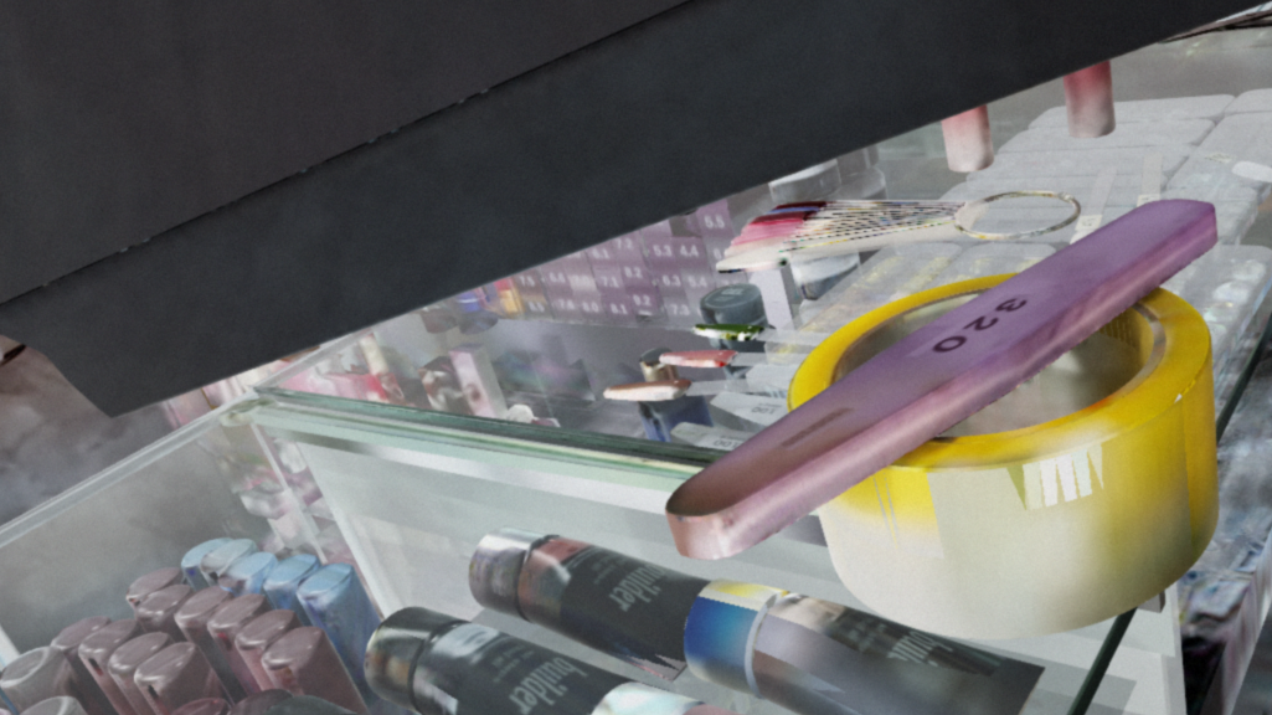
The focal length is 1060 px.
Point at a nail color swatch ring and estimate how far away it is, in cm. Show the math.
Position in the image: (783, 226)
Endpoints: (730, 242), (1077, 200)
Size in the image = sqrt((1077 - 730)**2 + (242 - 200)**2) = 350 px
Real size ~ 16.6 cm
Depth = focal length * real size / size in the image = 1060 * 16.6 / 350 = 50.3 cm
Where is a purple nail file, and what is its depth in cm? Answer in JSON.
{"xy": [1018, 320], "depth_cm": 25.7}
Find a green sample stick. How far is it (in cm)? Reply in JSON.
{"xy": [745, 332], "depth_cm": 43.7}
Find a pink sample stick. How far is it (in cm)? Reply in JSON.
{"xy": [693, 356], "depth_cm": 42.6}
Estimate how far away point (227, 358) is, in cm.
15.8
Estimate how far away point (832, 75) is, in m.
0.12
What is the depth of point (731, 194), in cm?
13.3
